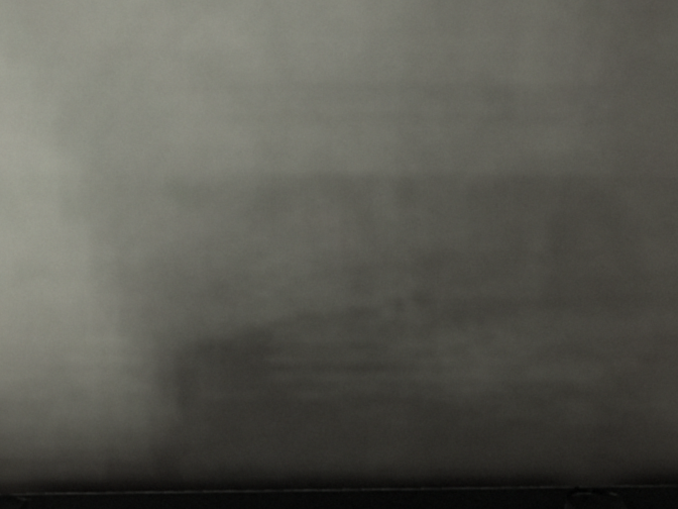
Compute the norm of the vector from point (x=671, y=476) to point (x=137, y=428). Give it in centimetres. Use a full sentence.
As the crow flies, point (x=671, y=476) to point (x=137, y=428) is 11.7 cm.

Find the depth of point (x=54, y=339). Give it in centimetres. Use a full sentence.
From where the picture was taken, point (x=54, y=339) is about 15.3 cm away.

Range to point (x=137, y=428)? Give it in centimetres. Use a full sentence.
The distance between the lens and point (x=137, y=428) is 15.9 cm.

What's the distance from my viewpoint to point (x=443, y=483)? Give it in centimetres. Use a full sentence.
Point (x=443, y=483) is at a depth of 16.4 cm.

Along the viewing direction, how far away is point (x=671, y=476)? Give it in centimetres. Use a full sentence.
The estimated depth of point (x=671, y=476) from the camera is 16.5 cm.

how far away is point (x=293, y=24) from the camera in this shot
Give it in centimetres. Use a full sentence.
Point (x=293, y=24) has a depth from the camera of 13.7 cm.

